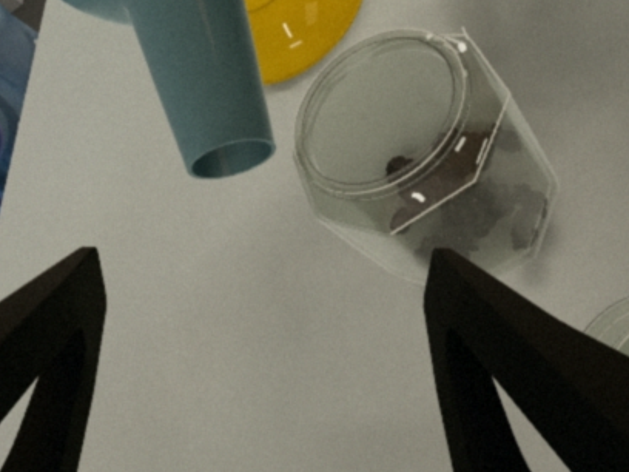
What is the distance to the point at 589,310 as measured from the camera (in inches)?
13.79

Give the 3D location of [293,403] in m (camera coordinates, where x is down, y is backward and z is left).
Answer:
(0.109, -0.423, 0.015)

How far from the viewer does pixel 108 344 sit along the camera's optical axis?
0.538 m

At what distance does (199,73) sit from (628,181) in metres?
0.292

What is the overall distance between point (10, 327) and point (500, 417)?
7.4cm

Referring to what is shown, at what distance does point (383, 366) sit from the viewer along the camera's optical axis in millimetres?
400

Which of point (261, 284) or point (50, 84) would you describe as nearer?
point (261, 284)

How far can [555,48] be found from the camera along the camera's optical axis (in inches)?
16.41

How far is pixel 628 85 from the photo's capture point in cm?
38.3

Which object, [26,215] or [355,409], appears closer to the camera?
[355,409]

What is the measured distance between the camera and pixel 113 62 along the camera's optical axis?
711 millimetres

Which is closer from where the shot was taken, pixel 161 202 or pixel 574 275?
pixel 574 275

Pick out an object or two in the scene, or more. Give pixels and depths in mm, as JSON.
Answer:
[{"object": "clear jar", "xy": [432, 84], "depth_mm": 380}]

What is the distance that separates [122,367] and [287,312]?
0.164 metres

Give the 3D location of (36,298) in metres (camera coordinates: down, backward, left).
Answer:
(0.009, -0.086, 0.039)

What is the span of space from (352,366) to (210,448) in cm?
12.1

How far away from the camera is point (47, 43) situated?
0.826m

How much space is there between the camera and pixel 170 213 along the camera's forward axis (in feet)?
1.831
